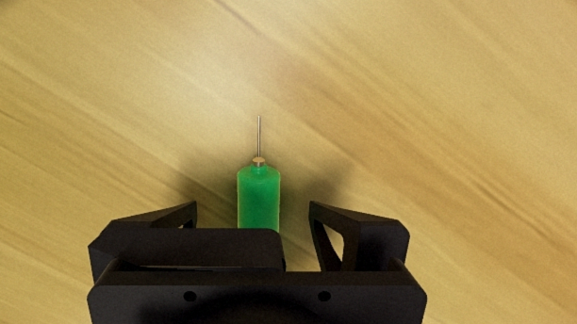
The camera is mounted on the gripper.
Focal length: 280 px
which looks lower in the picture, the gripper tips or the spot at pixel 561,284 The spot at pixel 561,284.
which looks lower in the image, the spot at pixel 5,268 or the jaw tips The spot at pixel 5,268.
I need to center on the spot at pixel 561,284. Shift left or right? Right.
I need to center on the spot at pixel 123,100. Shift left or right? Left.
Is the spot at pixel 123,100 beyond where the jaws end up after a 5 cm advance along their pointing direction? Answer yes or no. No.
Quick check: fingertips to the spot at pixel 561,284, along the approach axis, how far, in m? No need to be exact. ~0.02 m.
